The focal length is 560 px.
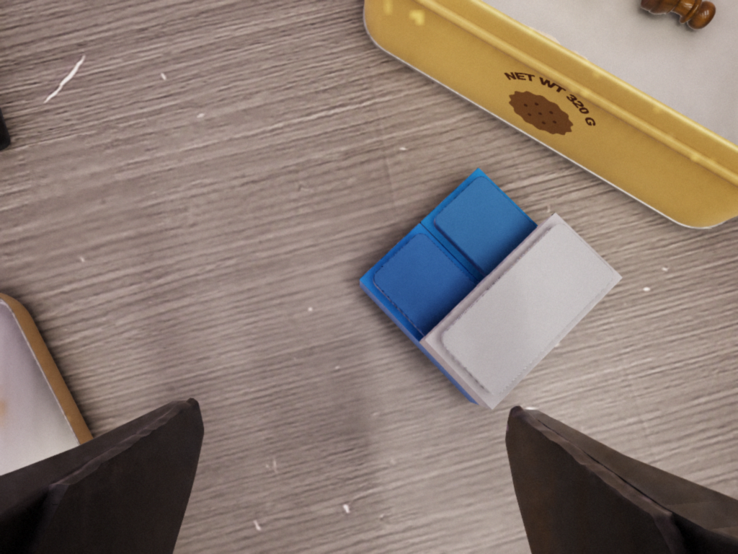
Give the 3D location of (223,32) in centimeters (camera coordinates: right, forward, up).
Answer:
(-6.4, 24.5, 10.8)

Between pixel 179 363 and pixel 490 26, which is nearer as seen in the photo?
pixel 490 26

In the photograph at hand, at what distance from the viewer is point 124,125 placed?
238mm

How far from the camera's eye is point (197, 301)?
0.23 meters

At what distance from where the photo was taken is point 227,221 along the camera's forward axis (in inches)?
9.12

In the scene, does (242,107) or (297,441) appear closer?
(297,441)

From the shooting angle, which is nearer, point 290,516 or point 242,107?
point 290,516

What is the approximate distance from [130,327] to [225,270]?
0.145 ft

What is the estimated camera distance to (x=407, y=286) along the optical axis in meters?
0.20

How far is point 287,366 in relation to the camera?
0.730 feet

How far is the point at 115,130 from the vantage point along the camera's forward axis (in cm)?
23.8

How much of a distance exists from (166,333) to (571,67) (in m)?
0.18

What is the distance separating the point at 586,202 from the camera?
234 millimetres

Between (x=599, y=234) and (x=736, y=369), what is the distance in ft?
0.25

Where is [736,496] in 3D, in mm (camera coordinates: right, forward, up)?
(143, 216, -85)

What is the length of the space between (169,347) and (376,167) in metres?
0.11

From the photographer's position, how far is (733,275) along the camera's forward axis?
230mm

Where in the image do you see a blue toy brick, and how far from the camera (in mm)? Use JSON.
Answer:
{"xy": [481, 247], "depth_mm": 206}
